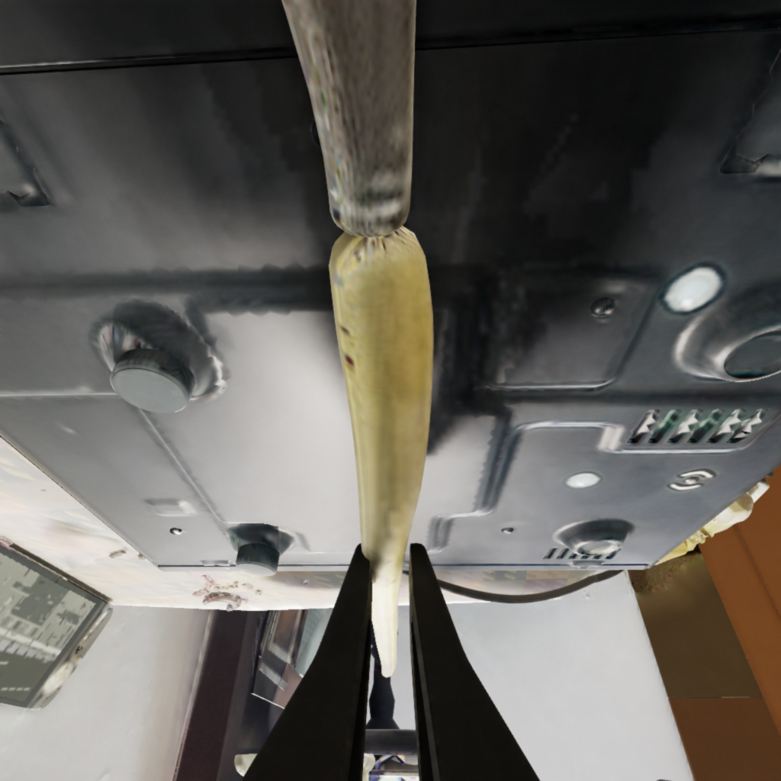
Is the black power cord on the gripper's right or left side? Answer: Right.
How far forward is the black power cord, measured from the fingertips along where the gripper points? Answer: 5.2cm.
